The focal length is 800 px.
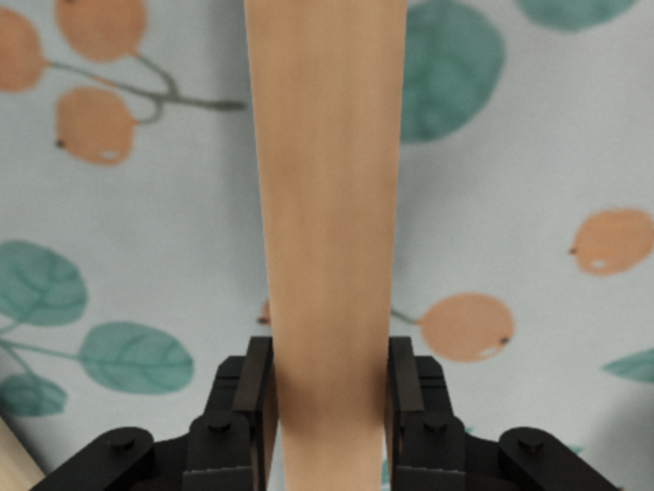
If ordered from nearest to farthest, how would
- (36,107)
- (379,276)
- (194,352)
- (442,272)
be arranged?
(379,276) → (36,107) → (442,272) → (194,352)

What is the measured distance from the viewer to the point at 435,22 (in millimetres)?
175

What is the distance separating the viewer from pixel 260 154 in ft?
0.49

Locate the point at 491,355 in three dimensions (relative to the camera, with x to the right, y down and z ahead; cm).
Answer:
(5.0, 3.4, 24.5)

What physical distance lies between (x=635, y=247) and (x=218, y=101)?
118 mm

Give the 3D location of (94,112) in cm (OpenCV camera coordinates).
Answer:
(-5.5, -3.1, 19.1)

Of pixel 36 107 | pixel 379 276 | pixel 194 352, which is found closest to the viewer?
pixel 379 276

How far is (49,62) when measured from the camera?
0.18 meters

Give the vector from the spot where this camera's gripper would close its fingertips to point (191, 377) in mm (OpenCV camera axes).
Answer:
(-43, 7, 53)

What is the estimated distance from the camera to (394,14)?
0.13 metres

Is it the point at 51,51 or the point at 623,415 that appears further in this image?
the point at 623,415

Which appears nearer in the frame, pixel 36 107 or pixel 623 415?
pixel 36 107

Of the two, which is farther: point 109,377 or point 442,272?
point 109,377

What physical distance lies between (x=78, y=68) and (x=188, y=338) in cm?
9.1

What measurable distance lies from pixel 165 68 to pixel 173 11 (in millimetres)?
14

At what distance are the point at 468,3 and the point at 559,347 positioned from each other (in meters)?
0.12

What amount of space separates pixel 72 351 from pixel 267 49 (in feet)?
0.49

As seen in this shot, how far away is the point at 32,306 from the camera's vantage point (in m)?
0.23

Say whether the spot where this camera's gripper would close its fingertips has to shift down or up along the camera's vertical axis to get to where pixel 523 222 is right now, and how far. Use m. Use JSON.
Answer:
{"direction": "up", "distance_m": 0.040}

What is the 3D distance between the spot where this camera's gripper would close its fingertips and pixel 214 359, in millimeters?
59

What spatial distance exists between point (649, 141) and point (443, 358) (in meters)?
0.09

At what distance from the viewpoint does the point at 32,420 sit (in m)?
0.27

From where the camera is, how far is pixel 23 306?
9.20 inches

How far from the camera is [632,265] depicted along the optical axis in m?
0.22

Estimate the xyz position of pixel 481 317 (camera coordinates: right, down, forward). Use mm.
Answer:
(45, 21, 235)

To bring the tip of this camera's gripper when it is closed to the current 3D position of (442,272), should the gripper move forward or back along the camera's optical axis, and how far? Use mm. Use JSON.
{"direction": "forward", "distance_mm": 22}

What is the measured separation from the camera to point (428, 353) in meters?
0.24
